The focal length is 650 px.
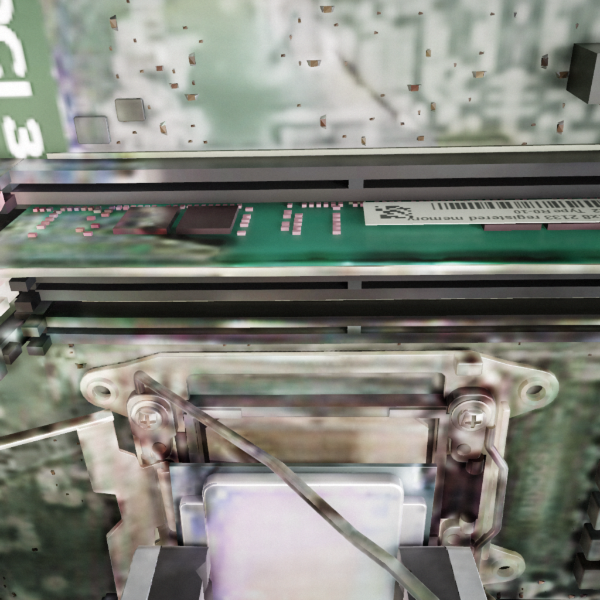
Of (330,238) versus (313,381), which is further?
(313,381)

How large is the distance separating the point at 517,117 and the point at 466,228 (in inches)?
0.98

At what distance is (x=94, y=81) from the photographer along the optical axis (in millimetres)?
115

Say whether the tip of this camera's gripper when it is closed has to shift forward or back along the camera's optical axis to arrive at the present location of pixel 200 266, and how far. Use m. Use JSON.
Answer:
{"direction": "back", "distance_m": 0.041}

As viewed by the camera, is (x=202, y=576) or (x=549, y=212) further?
(x=202, y=576)

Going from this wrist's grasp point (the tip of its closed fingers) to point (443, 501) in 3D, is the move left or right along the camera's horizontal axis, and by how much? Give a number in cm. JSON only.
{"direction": "right", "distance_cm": 3.4}

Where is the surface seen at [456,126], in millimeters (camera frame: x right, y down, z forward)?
(28, -31, 116)

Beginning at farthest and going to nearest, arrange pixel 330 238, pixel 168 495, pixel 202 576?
pixel 168 495 > pixel 202 576 > pixel 330 238

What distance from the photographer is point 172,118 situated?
11.8 centimetres

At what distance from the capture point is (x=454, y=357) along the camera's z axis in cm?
13.5

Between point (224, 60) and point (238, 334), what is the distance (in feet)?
0.169

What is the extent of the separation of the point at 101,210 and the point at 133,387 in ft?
0.145

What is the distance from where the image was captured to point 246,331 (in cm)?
13.2

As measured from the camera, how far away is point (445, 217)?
10.7 cm

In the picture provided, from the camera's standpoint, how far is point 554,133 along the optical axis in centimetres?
11.6

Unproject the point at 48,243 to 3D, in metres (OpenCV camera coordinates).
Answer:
(-0.041, -0.009, 0.106)

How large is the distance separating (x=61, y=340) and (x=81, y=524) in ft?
0.204

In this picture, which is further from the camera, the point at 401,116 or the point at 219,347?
the point at 219,347

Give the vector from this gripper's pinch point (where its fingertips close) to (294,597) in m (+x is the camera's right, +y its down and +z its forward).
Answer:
(-0.002, 0.007, 0.000)

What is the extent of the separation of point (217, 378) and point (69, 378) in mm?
34

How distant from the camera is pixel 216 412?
0.469ft

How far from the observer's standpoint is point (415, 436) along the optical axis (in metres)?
0.147

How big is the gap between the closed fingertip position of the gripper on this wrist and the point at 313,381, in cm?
3.8

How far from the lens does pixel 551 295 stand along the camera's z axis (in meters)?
0.123

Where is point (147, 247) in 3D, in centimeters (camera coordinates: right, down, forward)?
(-2.4, -0.8, 10.4)

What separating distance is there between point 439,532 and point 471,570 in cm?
3.8

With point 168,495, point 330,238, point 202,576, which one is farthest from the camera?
point 168,495
